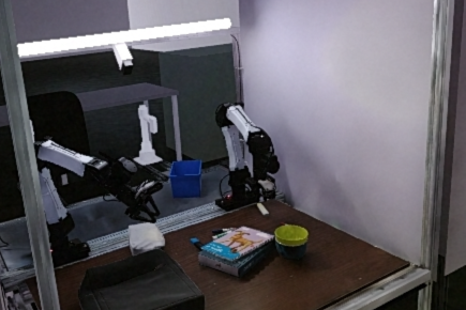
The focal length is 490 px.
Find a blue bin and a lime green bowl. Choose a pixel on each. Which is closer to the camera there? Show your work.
Blue bin: at (181, 173), depth ≈ 244.4 cm
Lime green bowl: at (284, 233), depth ≈ 174.9 cm
Comparison: 174.9 < 244.4
Closer to the camera: lime green bowl
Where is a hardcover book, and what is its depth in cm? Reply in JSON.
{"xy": [246, 261], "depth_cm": 162.5}
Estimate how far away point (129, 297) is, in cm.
137.6
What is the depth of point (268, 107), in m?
2.228
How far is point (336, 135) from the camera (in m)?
1.893
